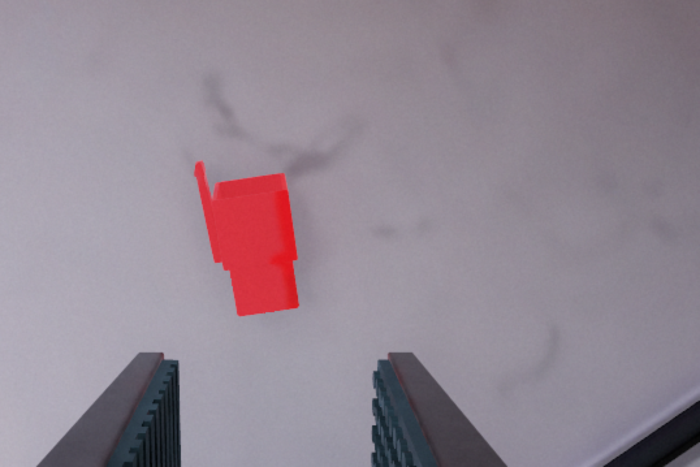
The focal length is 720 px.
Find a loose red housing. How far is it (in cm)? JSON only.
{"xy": [234, 215], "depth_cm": 15.7}
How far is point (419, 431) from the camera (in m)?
0.101
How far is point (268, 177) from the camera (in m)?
0.172
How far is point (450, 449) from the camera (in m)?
0.093
